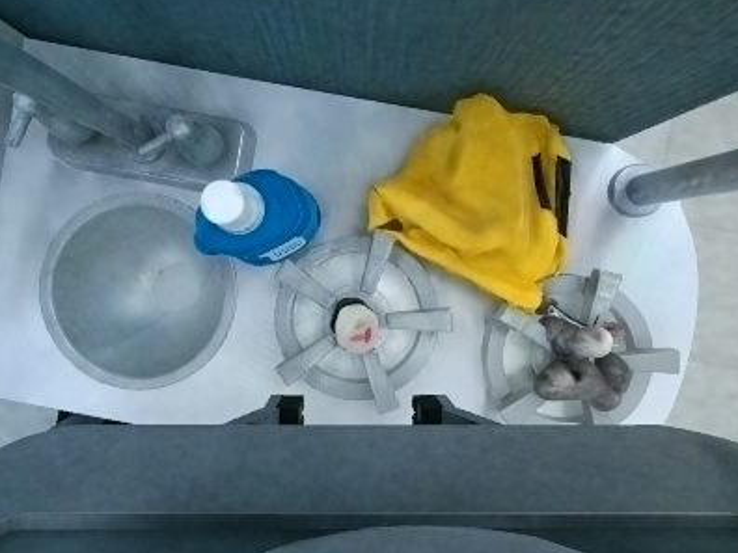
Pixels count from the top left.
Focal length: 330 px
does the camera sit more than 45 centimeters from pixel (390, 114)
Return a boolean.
false
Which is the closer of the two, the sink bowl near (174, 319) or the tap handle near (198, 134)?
The tap handle is closest.
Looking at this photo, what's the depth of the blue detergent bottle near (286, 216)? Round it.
Roughly 17 centimeters.
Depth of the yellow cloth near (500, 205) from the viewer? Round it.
The depth is 21 centimeters.
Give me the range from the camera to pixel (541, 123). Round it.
24 centimeters, roughly.
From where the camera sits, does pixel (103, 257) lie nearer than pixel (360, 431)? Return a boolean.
false
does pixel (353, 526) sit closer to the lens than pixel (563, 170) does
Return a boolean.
true
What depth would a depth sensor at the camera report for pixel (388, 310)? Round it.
About 26 centimeters.
